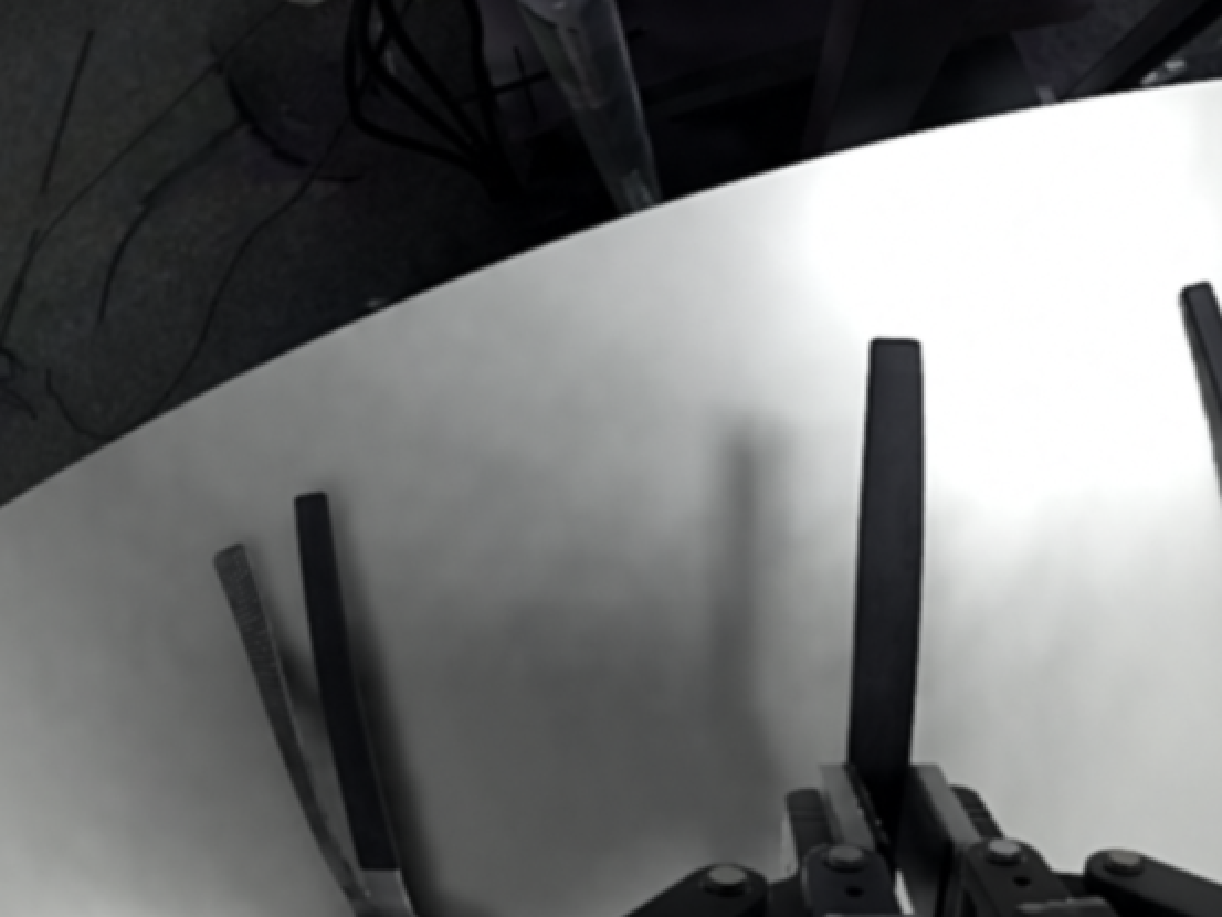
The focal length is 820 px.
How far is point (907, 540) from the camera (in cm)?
14.7
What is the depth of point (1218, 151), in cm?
18.7
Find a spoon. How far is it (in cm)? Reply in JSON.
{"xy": [325, 641], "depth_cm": 21.3}
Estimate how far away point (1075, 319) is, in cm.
19.7
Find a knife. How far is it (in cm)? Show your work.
Position in the image: (889, 478)
Edge pixels: (853, 610), (921, 613)
Size in the image = √((921 - 853)² + (613 - 610)²) = 68 px
Physical size ≈ 1.3 cm
Distance = focal length · physical size / size in the image = 820 · 1.3 / 68 = 15.7 cm
